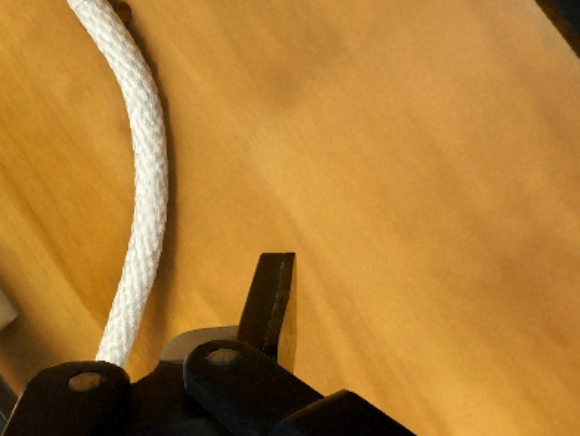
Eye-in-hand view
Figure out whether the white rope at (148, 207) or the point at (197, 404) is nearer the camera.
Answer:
the point at (197, 404)
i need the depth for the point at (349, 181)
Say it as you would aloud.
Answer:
thirty-three centimetres
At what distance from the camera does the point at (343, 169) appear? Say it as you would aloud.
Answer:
thirty-three centimetres
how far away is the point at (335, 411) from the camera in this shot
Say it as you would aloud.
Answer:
nine centimetres
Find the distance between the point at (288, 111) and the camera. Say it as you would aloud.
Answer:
thirty-four centimetres
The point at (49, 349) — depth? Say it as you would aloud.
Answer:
forty-eight centimetres
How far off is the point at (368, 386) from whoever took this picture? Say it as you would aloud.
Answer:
thirty-six centimetres
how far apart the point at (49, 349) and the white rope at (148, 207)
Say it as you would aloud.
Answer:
fifteen centimetres
